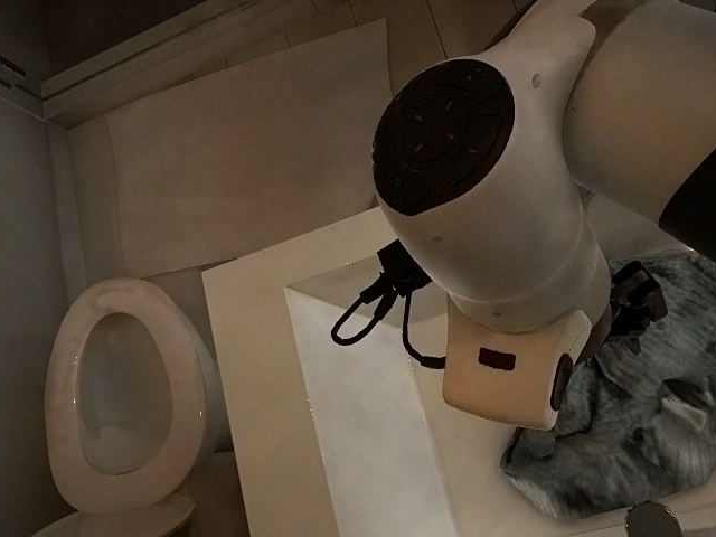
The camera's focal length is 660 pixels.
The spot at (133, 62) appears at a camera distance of 191 cm.
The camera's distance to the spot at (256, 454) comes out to 69 cm.
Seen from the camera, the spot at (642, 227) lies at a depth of 69 cm.
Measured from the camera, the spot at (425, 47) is 171 cm away.
